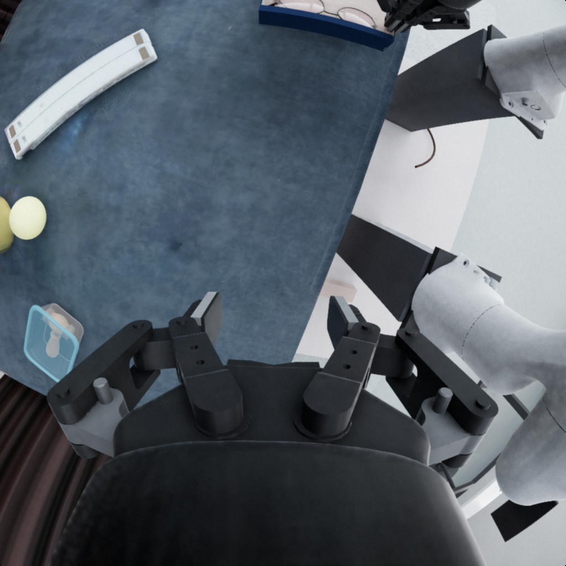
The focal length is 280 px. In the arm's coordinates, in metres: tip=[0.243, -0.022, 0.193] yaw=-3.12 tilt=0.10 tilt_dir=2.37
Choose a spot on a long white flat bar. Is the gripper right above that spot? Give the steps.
Long white flat bar: pixel (100, 79)
Spot straight below the gripper: (265, 226)
Error right in the image ≈ -0.257 m
Error up in the image ≈ 0.242 m
Image right, in the arm's axes = (cos(yaw), sin(yaw)) = (cos(-3.12), sin(-3.12)) = (-1.000, -0.022)
Image up, in the arm's axes = (-sin(yaw), cos(yaw)) = (0.022, -1.000)
Move = error right × image right + error up × image up = -0.257 × (-1.000, -0.022) + 0.242 × (0.022, -1.000) = (0.262, -0.236) m
New position = tip + move = (0.243, -0.022) + (0.262, -0.236) = (0.505, -0.258) m
Distance to move = √(0.262² + (-0.236)²) = 0.353 m
Lined up (within 0.02 m)? 0.353 ≥ 0.02, so no
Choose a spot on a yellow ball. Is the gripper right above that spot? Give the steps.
Yellow ball: pixel (24, 214)
Spot straight below the gripper: (265, 226)
Error right in the image ≈ -0.389 m
Error up in the image ≈ 0.049 m
Image right, in the arm's axes = (cos(yaw), sin(yaw)) = (cos(-3.12), sin(-3.12)) = (-1.000, -0.022)
Image up, in the arm's axes = (-sin(yaw), cos(yaw)) = (0.022, -1.000)
Move = error right × image right + error up × image up = -0.389 × (-1.000, -0.022) + 0.049 × (0.022, -1.000) = (0.390, -0.040) m
New position = tip + move = (0.243, -0.022) + (0.390, -0.040) = (0.633, -0.062) m
Distance to move = √(0.390² + (-0.040)²) = 0.392 m
Lined up (within 0.02 m)? 0.392 ≥ 0.02, so no
